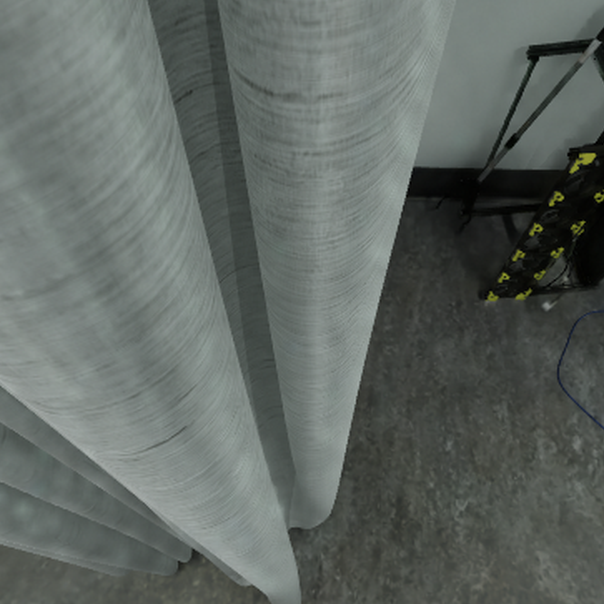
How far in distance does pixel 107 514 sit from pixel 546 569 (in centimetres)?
123.9

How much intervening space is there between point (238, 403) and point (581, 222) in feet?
4.862

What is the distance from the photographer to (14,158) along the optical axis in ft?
0.240

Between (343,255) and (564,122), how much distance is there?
1.760 meters

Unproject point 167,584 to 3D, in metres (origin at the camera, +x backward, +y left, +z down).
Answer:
(-1.332, 0.378, 0.795)

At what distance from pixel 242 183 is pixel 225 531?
0.635ft

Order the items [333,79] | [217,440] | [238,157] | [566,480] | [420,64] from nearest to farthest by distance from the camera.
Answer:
[333,79]
[420,64]
[217,440]
[238,157]
[566,480]

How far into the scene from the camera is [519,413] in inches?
62.94

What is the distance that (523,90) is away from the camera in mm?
1529

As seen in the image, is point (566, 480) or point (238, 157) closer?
point (238, 157)

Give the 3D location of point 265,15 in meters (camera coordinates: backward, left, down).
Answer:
(-0.109, 0.008, -0.055)

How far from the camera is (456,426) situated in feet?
5.164

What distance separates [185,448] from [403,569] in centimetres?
142.3

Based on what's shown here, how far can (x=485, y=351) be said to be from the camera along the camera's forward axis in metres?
1.697

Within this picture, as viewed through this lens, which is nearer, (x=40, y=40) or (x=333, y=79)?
(x=40, y=40)

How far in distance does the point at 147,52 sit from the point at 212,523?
226 millimetres

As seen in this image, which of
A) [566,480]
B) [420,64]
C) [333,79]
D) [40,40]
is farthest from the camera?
[566,480]

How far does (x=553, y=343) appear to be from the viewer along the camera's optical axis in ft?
5.626

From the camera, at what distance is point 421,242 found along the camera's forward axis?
74.80 inches

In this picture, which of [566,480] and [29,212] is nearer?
[29,212]

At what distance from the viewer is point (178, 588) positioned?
1329 mm

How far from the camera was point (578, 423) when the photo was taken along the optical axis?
158.7 cm

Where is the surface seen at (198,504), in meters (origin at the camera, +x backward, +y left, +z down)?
(-0.220, 0.047, 0.092)
